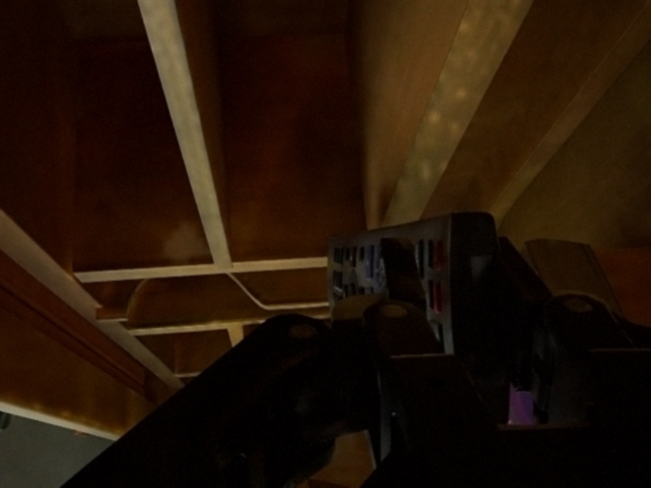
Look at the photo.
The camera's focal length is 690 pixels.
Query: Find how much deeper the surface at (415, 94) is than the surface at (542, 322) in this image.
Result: Estimated 107 mm.
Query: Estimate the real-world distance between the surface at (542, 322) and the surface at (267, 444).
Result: Best guess: 58 mm.
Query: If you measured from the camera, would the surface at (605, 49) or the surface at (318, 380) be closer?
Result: The surface at (318, 380).
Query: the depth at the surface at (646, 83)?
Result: Close to 382 mm.
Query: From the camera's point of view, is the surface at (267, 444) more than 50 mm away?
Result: Yes
